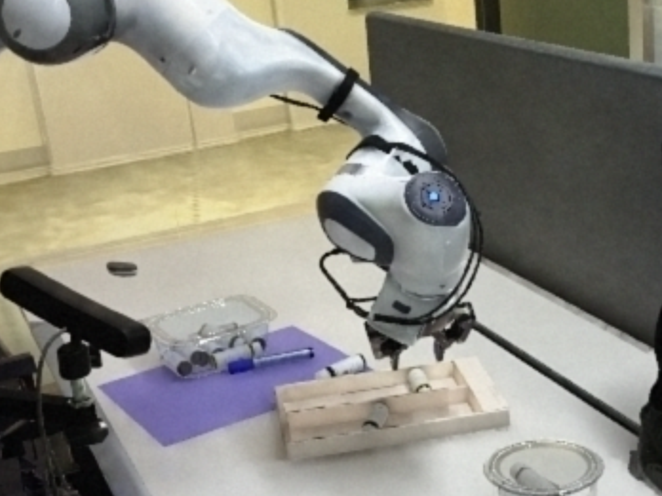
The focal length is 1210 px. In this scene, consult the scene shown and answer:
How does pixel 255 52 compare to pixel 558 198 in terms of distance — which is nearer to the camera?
pixel 255 52

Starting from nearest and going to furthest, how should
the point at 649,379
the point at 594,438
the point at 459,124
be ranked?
the point at 594,438 < the point at 649,379 < the point at 459,124

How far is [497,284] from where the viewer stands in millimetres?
2036

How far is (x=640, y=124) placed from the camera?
5.371 feet

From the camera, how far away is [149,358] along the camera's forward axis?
1.894 metres

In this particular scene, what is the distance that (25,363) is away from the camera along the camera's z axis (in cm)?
175.4

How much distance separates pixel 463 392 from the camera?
5.262ft

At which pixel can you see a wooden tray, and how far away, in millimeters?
(432, 411), 1596 millimeters

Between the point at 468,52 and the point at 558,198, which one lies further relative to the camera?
the point at 468,52

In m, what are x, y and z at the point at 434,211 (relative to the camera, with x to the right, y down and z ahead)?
(0.111, -0.039, 1.293)

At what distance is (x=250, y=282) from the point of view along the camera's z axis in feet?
7.172

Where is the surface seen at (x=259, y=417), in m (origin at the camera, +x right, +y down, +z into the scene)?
(-0.096, 0.229, 1.647)

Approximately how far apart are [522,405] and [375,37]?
1073mm

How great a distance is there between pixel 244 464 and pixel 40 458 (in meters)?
0.246

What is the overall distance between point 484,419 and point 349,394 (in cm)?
23.0

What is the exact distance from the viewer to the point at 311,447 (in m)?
1.503

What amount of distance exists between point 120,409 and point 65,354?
1.994 feet

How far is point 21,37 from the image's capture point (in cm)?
125.6
